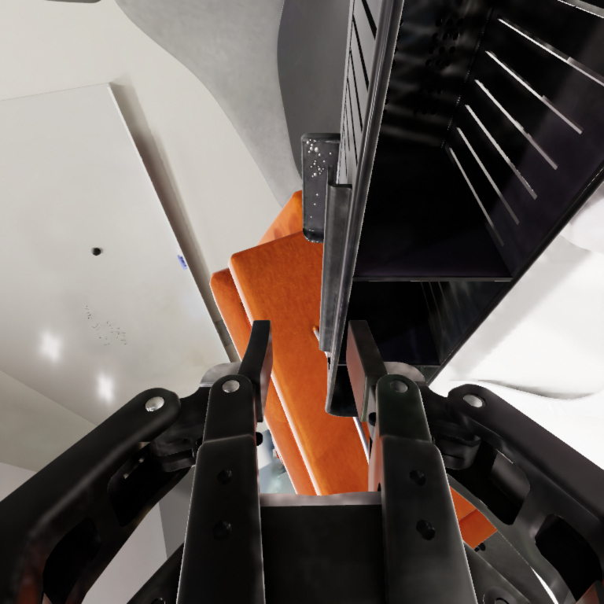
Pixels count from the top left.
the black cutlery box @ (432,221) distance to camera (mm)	125
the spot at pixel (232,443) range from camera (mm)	63
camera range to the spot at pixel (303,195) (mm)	208
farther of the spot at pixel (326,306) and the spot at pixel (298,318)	spot at pixel (298,318)
